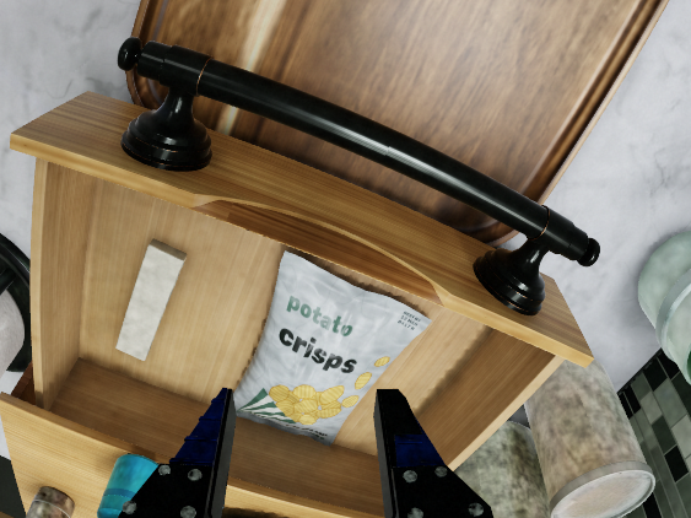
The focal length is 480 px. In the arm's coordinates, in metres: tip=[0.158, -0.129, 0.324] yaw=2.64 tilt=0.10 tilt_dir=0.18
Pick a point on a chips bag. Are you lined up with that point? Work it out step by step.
Chips bag: pixel (320, 360)
Where the gripper would land: (333, 154)
Gap right in the image ~ -0.004 m
Gap up in the image ~ -0.142 m
Image right, in the arm's axes = (cos(yaw), sin(yaw)) = (cos(2.64), sin(2.64)) = (-0.877, 0.481)
Image up, in the arm's axes = (-sin(yaw), cos(yaw)) = (-0.481, -0.877)
Move = gap right * image right + gap up * image up = -0.004 * (-0.877, 0.481) + (-0.142) * (-0.481, -0.877) = (0.072, 0.123) m
Goal = tip + move = (0.158, -0.129) + (0.072, 0.123) = (0.230, -0.006) m
Length of the move = sqrt(0.072**2 + 0.123**2) = 0.143 m
Lined up (within 0.02 m)? 0.143 >= 0.02, so no
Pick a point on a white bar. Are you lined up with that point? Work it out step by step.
White bar: pixel (136, 324)
Where the gripper would land: (333, 154)
Gap right in the image ~ -0.162 m
Gap up in the image ~ -0.131 m
Image right, in the arm's axes = (cos(yaw), sin(yaw)) = (cos(2.64), sin(2.64)) = (-0.877, 0.481)
Image up, in the arm's axes = (-sin(yaw), cos(yaw)) = (-0.481, -0.877)
Move = gap right * image right + gap up * image up = -0.162 * (-0.877, 0.481) + (-0.131) * (-0.481, -0.877) = (0.205, 0.037) m
Goal = tip + move = (0.158, -0.129) + (0.205, 0.037) = (0.363, -0.092) m
Length of the move = sqrt(0.205**2 + 0.037**2) = 0.208 m
Lined up (within 0.02 m)? 0.208 >= 0.02, so no
